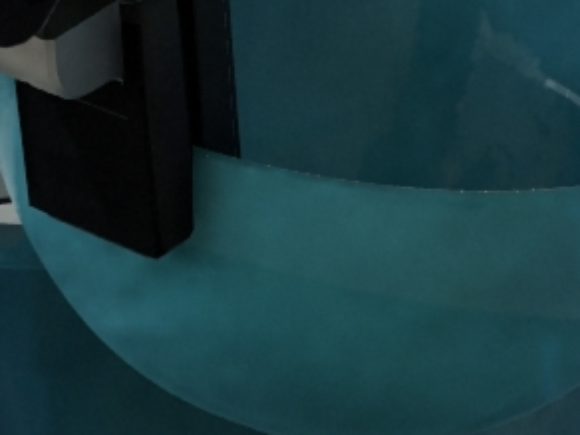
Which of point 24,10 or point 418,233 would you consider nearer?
point 24,10

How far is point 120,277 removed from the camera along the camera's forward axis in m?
0.573

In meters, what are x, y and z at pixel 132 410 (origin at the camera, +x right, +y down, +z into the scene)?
(-0.023, 0.028, 0.678)

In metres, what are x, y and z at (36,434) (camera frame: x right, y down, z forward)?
(-0.036, 0.031, 0.672)

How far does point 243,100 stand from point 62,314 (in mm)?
51

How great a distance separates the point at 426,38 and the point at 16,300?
0.073m

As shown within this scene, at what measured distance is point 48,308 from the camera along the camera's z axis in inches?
26.57

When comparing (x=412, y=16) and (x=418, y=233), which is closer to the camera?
(x=418, y=233)

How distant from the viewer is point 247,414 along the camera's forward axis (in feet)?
1.920

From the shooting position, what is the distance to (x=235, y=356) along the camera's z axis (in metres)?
0.573

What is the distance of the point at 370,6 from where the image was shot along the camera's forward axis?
646mm

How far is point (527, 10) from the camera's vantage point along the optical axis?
2.103 ft

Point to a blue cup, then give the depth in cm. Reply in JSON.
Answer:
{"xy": [505, 124], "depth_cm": 64.2}

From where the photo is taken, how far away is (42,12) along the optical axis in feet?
1.703

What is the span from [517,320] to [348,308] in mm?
21

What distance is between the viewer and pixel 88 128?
0.554 m

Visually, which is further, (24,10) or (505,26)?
(505,26)
